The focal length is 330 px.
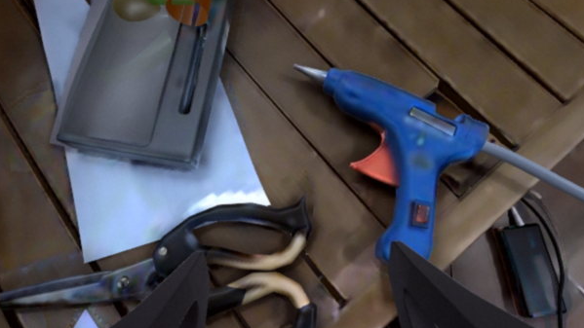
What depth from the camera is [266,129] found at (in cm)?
22.5

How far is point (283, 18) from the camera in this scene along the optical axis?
24.9 cm

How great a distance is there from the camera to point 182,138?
0.201 meters

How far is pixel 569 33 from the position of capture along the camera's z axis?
24.5cm

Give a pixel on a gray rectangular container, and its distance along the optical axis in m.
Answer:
[116, 73], 0.205 m

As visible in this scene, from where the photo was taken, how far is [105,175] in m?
0.214

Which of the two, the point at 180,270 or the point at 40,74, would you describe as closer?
the point at 180,270

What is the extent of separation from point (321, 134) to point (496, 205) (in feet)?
0.397

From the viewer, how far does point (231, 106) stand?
9.03 inches

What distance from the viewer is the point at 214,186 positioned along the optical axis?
21.2 cm

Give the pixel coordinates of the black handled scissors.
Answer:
(129, 276)

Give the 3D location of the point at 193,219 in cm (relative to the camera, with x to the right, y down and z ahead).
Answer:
(-5.9, 3.3, 19.7)

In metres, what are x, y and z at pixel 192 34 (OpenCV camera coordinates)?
(-0.067, -0.087, 0.221)

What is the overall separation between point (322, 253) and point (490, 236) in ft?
1.546

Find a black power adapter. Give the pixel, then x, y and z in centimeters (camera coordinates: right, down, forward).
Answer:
[532,286], at (36.6, 18.7, 50.2)

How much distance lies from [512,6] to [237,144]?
234mm

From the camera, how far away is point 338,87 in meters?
0.205

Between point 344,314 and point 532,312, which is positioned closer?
point 344,314

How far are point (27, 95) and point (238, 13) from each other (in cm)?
16.1

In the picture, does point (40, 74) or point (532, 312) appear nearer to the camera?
point (40, 74)

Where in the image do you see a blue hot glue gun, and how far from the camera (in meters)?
(380, 106), 0.197 meters
